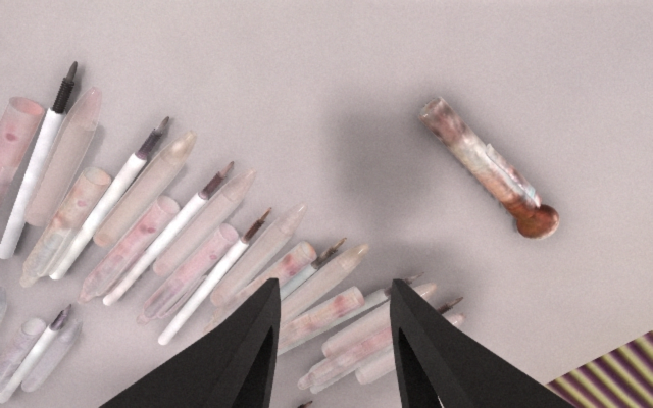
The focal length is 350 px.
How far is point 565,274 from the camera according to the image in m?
0.177

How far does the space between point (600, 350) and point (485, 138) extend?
0.153 meters

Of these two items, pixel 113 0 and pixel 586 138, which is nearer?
pixel 113 0

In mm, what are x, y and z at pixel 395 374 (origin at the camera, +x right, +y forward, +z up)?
(42, 215, -105)

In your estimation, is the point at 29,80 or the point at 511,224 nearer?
the point at 29,80

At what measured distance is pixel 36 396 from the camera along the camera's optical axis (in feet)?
0.753

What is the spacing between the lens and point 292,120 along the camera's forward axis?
0.142 meters

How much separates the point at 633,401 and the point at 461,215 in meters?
0.184

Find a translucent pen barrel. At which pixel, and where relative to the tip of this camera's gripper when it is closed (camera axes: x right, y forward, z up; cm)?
(39,203), offset (-12.5, 3.5, 2.9)

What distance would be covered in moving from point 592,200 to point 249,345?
16.2 centimetres

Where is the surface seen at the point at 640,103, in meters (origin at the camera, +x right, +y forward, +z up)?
(0.122, 0.136, 0.039)

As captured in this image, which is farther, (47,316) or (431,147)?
(47,316)

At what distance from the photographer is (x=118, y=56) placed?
0.132m

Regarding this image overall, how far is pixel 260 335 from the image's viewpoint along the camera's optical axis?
0.281 feet

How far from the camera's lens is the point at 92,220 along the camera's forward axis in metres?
0.158

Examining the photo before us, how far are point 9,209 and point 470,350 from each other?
0.664ft

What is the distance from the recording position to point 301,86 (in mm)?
136

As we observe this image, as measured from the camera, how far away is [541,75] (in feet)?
0.436
